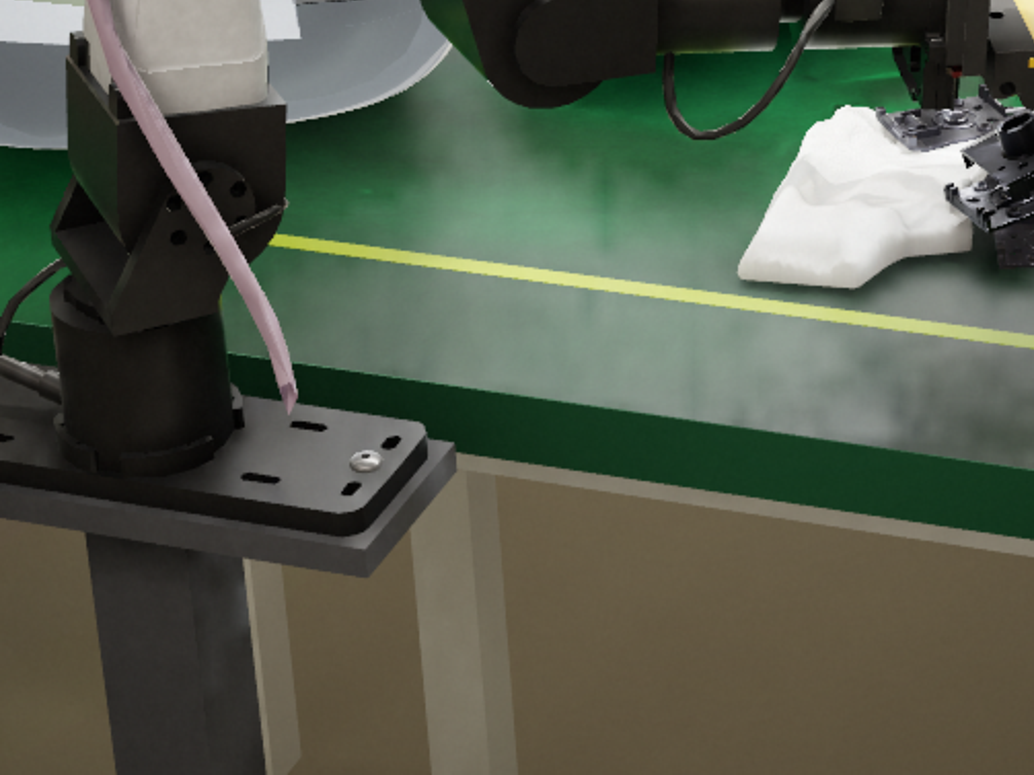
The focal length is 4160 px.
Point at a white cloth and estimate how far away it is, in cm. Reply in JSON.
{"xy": [884, 208], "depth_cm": 166.5}
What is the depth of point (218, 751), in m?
1.582
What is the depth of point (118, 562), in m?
1.548
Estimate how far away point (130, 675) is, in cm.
157.1
